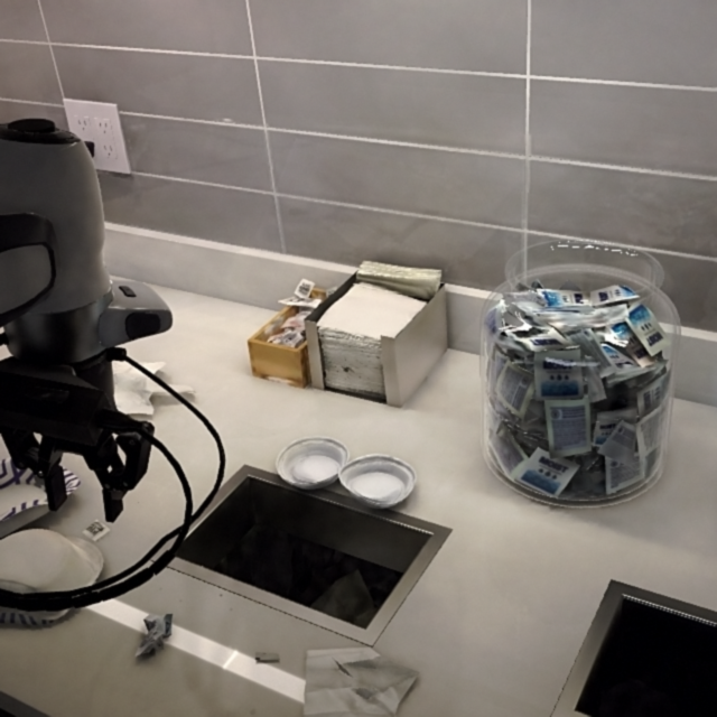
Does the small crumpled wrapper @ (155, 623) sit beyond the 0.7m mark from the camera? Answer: yes
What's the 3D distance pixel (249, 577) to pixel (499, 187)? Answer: 0.63m
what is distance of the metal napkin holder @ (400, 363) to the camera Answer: 1.24m
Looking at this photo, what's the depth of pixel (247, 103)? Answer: 1.37m
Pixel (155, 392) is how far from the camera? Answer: 1.35m
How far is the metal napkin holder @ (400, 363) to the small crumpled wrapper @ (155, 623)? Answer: 0.47m
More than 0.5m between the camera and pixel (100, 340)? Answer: yes
